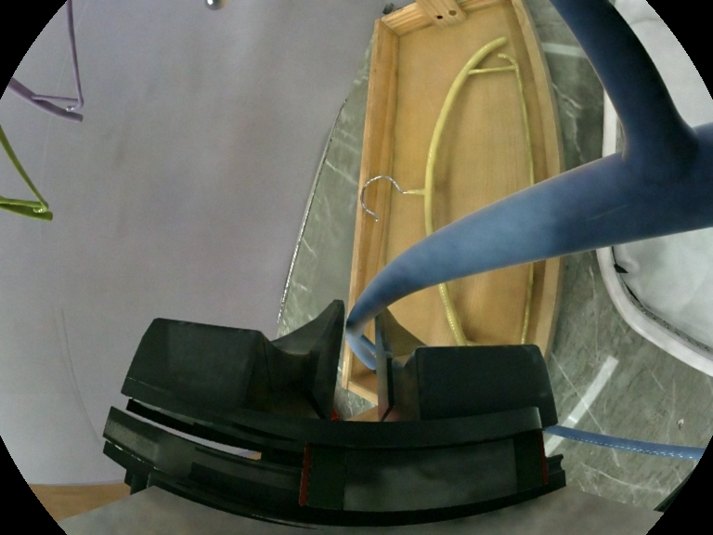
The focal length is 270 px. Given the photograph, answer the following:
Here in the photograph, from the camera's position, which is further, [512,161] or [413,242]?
[413,242]

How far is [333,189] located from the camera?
1.454 feet

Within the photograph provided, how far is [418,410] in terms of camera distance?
32 mm

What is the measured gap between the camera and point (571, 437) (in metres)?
0.071

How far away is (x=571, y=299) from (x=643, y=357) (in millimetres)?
103

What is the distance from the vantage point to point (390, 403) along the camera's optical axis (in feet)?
0.197

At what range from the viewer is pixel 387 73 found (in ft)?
1.079

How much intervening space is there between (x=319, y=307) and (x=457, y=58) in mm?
444

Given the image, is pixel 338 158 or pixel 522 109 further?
pixel 338 158

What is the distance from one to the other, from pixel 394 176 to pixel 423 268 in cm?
32.6

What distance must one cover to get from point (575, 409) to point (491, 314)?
14.3cm

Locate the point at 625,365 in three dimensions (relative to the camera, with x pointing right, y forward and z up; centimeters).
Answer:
(25.5, 15.4, -9.3)

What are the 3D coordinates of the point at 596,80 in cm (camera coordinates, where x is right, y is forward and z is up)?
(25.8, 15.8, 20.1)

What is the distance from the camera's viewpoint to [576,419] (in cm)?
18.1

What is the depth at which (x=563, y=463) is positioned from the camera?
0.587 ft

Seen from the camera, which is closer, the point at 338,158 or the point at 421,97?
the point at 421,97

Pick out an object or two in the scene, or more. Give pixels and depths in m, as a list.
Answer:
- yellow hanger [465,72]: 0.243 m
- blue hanger [648,189]: 0.013 m

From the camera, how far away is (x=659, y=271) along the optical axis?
0.096m
